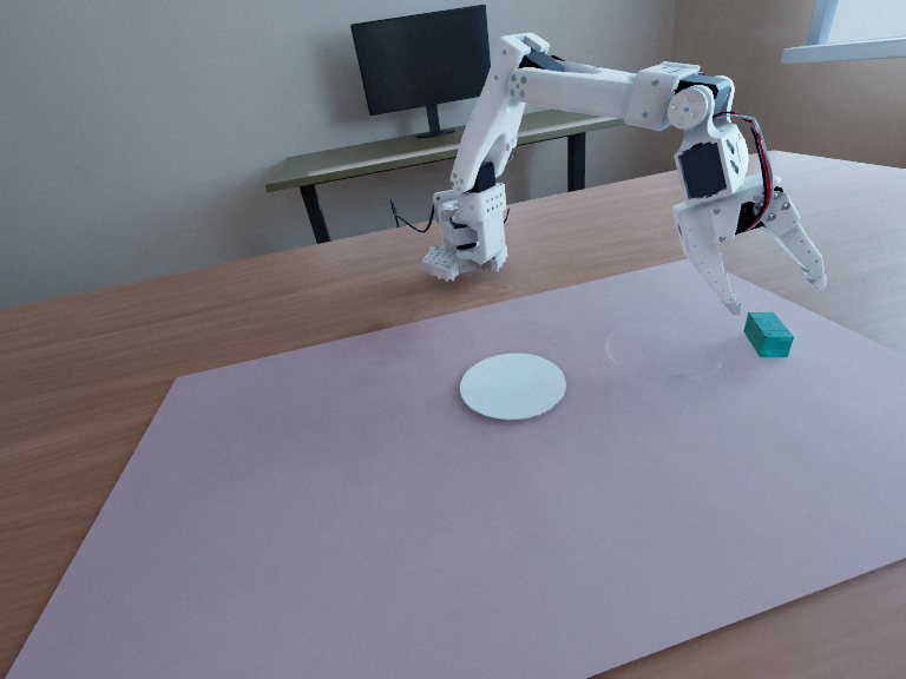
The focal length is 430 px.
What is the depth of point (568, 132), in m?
1.724
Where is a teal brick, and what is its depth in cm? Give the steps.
Position in the image: (763, 329)
Edges: (745, 334), (792, 334)
Size in the image = 792 - 745 = 47 px
True size ≈ 3.7 cm
Distance = focal length · true size / size in the image = 430 · 3.7 / 47 = 33.9 cm
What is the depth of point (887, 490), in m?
0.245
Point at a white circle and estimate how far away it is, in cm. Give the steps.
Position in the image: (534, 376)
Edges: (460, 387), (565, 387)
Size in the image = 565 - 460 = 105 px
True size ≈ 8.8 cm
Distance = focal length · true size / size in the image = 430 · 8.8 / 105 = 36.0 cm
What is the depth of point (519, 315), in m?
0.472
